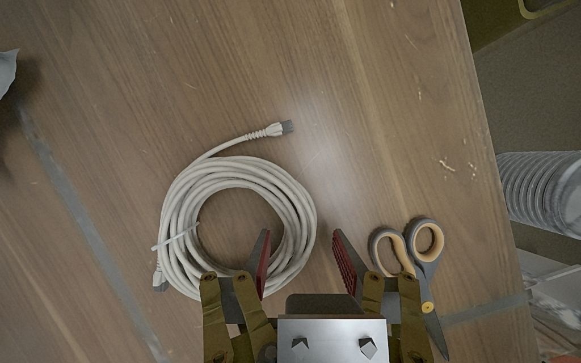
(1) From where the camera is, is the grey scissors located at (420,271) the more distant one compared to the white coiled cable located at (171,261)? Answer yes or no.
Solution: Yes.
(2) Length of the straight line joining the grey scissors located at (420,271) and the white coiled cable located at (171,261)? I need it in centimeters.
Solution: About 26.6 centimeters.
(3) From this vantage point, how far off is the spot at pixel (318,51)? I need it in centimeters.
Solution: About 18.4 centimeters.
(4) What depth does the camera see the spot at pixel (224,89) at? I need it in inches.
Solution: About 7.4 inches.
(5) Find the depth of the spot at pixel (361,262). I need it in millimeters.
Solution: About 124 millimeters.
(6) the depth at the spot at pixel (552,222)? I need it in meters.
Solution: About 0.538 meters.
